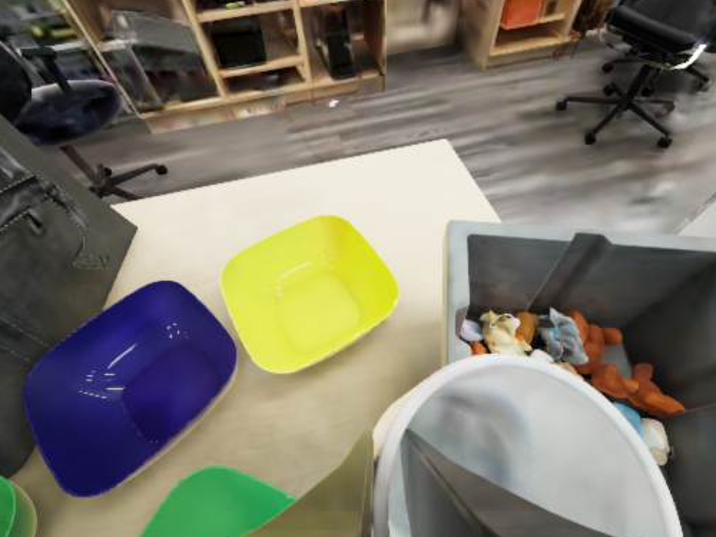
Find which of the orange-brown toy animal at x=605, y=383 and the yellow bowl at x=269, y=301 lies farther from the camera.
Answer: I think the yellow bowl.
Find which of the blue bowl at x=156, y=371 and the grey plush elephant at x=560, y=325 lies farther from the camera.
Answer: I think the blue bowl.
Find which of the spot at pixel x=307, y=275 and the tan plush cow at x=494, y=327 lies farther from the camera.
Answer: I think the spot at pixel x=307, y=275.
